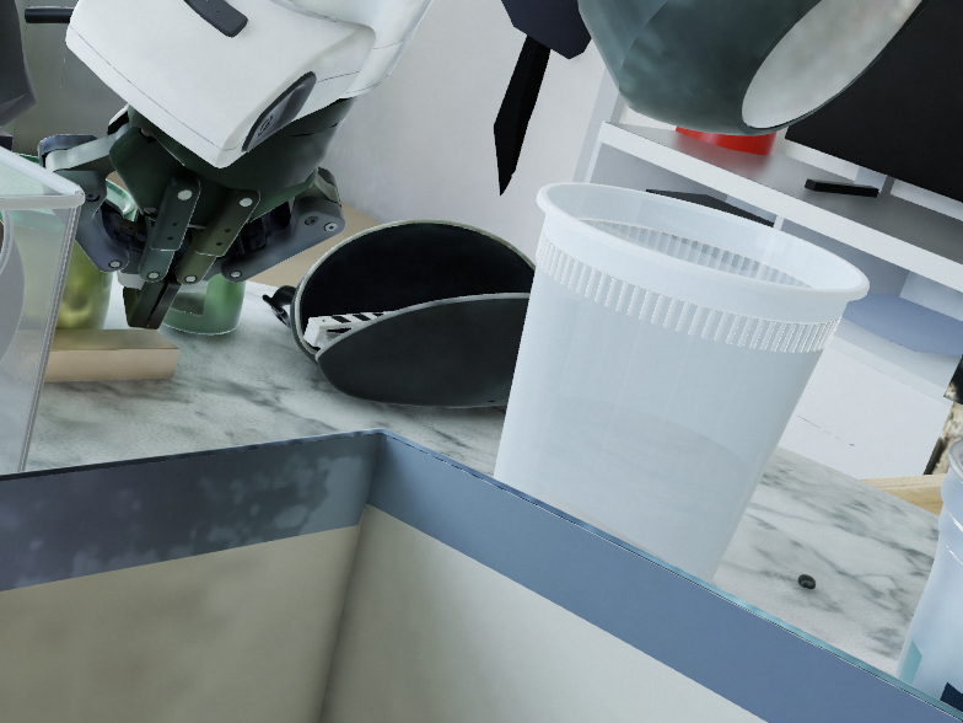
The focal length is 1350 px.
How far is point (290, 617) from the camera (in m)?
0.30
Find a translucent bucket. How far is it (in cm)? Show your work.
Position in the image: (656, 384)
Edges: (529, 300), (786, 425)
Size in the image = sqrt((786 - 529)^2 + (425 - 300)^2) = 286 px
Real size: about 9.7 cm
Distance = focal length * real size / size in the image = 1350 * 9.7 / 286 = 45.8 cm
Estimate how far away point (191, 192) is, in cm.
51.7
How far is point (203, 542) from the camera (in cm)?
27.2
